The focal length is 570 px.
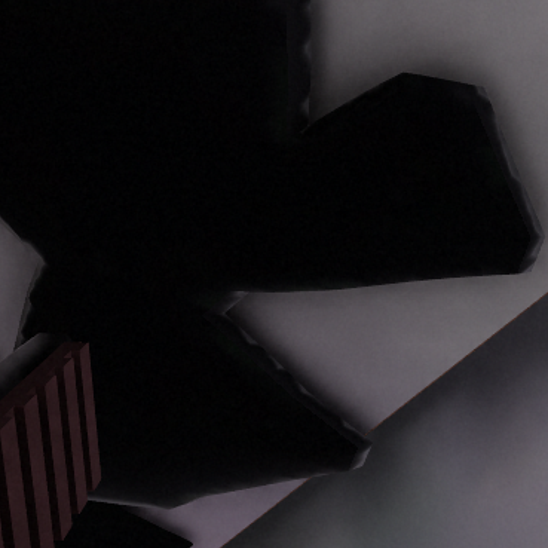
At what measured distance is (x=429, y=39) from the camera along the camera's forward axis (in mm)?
80

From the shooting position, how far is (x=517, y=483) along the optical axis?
0.460 m

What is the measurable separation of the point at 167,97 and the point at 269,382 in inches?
2.39

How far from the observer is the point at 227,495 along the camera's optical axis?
0.151 m

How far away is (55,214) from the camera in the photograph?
0.314 feet

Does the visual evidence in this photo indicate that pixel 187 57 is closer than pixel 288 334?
Yes

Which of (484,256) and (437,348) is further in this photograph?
(437,348)

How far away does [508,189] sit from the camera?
0.289 feet

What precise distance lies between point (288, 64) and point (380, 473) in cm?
57.9

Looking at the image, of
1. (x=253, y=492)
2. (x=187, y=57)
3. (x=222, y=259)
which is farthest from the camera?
(x=253, y=492)

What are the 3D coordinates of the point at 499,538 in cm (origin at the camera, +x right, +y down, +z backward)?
(17.3, 19.9, -45.0)

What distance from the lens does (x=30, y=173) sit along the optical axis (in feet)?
0.300

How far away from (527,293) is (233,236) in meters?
0.057

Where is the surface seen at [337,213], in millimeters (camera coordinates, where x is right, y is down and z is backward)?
(10, -10, -91)

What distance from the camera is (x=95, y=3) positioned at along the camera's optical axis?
2.98 inches

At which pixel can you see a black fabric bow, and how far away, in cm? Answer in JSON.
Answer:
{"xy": [159, 126], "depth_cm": 8.5}

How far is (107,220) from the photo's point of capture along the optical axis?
0.312ft

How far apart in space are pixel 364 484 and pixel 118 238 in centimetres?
57.2
